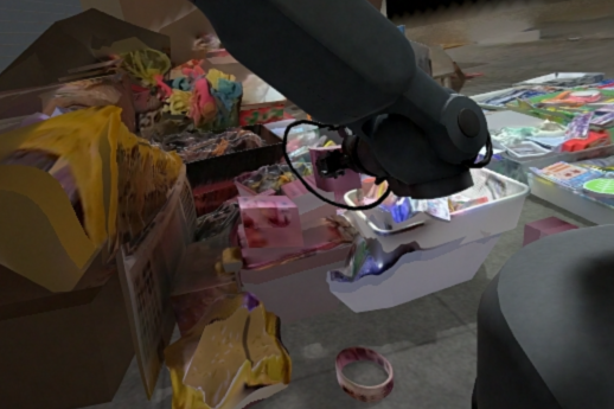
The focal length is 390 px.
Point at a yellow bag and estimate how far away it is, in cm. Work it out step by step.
Position in the image: (235, 327)
Edge pixels: (173, 393), (280, 324)
Apparent size = sqrt((280 - 173)^2 + (393 - 324)^2) = 127 px
True size ≈ 19.4 cm
Distance from the camera = focal length * true size / apparent size = 390 * 19.4 / 127 = 59.6 cm
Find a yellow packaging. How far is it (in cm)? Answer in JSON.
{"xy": [88, 190], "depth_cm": 46.9}
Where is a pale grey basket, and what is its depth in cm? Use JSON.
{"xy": [364, 292], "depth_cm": 65.0}
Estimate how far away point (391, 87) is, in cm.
31.1
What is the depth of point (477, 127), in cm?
33.8
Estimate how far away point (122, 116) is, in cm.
100.3
